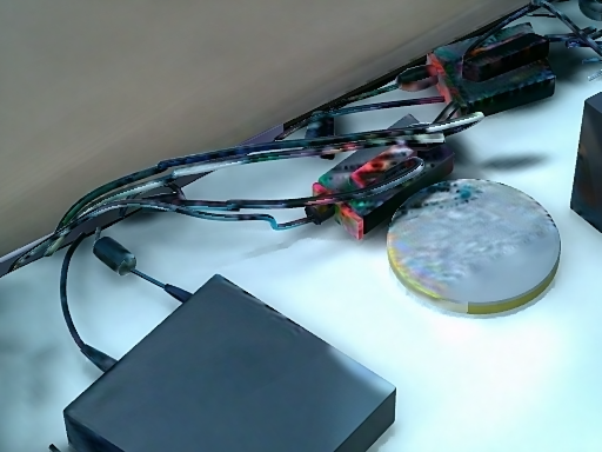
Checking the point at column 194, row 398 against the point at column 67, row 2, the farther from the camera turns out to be the point at column 67, row 2.
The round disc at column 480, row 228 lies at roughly 44.3 in from the camera.
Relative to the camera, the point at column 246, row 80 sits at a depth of 49.8 in.
